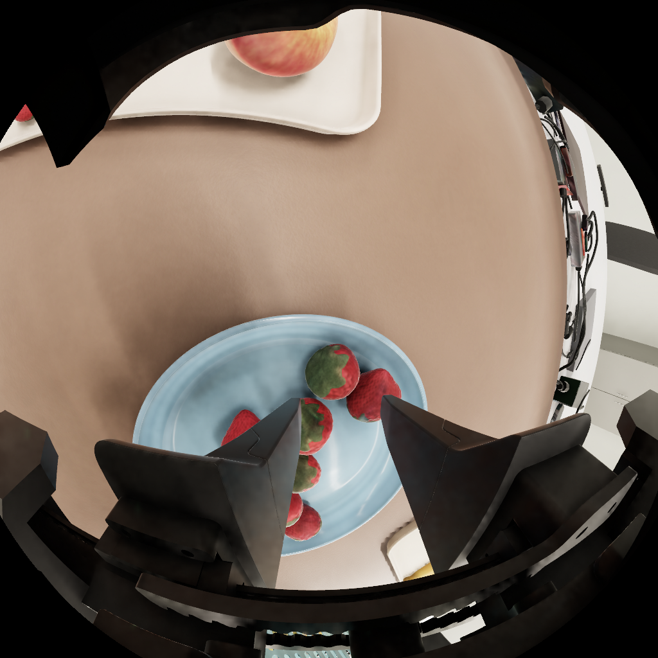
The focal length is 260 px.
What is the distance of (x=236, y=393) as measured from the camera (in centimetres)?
14.3

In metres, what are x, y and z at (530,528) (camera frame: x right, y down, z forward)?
(0.037, 0.037, 0.027)

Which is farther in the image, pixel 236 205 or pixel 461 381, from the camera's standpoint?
pixel 461 381

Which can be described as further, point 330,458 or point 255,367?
point 330,458

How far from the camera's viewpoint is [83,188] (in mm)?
85

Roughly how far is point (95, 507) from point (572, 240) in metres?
0.731

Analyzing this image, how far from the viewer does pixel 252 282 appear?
5.49 inches

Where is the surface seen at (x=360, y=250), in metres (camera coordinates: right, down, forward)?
(0.020, -0.050, 0.161)

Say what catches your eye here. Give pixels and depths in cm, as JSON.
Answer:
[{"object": "strawberry", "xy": [337, 360], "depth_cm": 13.6}]

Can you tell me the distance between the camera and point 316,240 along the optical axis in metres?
0.148

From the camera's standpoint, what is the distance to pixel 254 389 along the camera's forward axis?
146 millimetres

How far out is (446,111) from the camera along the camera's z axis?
16.5cm

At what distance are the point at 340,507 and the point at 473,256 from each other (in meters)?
0.253

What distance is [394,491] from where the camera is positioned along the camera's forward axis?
18.2 centimetres

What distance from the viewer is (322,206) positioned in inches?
5.71

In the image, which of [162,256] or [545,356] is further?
[545,356]

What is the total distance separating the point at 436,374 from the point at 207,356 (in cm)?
18.3

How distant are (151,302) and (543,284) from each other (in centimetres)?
44.0
